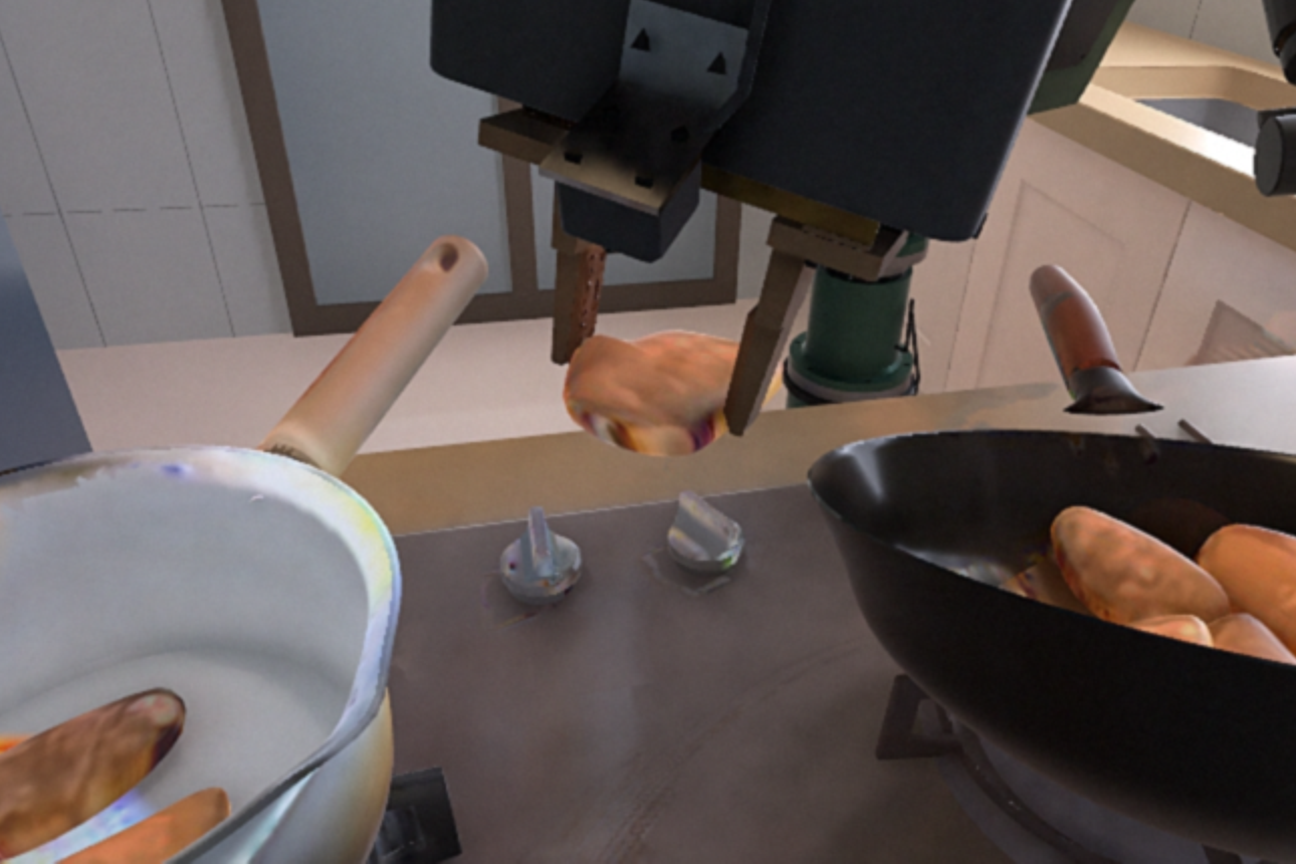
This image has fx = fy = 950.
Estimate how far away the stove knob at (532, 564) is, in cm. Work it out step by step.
Actual size ~ 4.1 cm
Edge pixels: (508, 587), (564, 537)
Size in the image = sqrt((564 - 508)**2 + (587 - 537)**2) = 75 px
Distance from the camera = focal length * actual size / size in the image = 950 * 4.1 / 75 = 51.9 cm
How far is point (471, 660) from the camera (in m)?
0.457
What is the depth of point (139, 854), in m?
0.285
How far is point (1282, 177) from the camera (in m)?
0.784
